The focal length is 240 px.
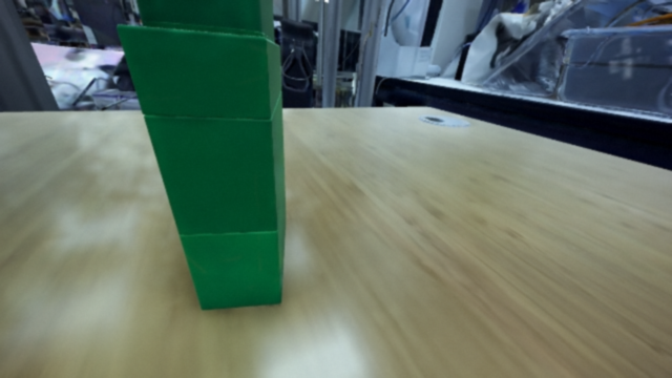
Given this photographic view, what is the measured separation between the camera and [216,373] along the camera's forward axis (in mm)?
78

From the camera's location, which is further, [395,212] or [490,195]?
[490,195]

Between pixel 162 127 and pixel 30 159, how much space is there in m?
0.254

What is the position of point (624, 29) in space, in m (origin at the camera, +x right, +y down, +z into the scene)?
(0.498, -0.275, 0.421)

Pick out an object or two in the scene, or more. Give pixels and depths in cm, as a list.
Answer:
- clear plastic bin [620, 56]: 44.5 cm
- green toy brick [201, 76]: 5.8 cm
- grommet cap [459, 123]: 44.3 cm

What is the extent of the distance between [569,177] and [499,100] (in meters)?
0.410

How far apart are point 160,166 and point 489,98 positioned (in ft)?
2.339

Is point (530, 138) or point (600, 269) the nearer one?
point (600, 269)

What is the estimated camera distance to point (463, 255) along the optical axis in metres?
0.135

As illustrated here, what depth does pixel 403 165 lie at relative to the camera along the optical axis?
249 millimetres

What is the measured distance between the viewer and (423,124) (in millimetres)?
426

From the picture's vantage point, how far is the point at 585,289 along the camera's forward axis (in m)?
0.120

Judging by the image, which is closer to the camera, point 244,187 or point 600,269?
point 244,187

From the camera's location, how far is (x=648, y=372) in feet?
0.288

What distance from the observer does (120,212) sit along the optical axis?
0.148 m

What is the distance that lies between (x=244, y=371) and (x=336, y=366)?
3.0 cm

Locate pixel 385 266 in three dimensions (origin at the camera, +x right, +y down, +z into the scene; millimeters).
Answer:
(25, 39, 124)

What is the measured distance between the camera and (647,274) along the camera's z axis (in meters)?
0.132
